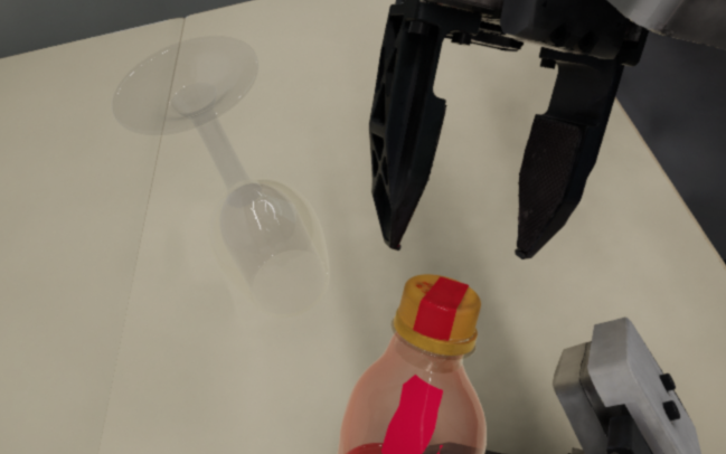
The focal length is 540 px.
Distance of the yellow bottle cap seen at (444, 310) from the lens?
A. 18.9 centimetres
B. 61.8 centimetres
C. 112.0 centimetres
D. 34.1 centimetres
A.

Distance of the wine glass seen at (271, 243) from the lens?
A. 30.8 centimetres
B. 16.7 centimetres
A.

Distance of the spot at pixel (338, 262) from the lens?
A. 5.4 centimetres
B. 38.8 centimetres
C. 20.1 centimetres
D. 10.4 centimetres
B.

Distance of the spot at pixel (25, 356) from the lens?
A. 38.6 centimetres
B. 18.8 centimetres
A.

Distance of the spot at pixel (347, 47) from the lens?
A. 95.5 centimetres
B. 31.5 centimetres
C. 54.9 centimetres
C.

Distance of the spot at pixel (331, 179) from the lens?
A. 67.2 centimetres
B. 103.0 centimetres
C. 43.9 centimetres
C.

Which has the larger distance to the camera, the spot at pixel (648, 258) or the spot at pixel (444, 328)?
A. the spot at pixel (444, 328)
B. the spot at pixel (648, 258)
B.

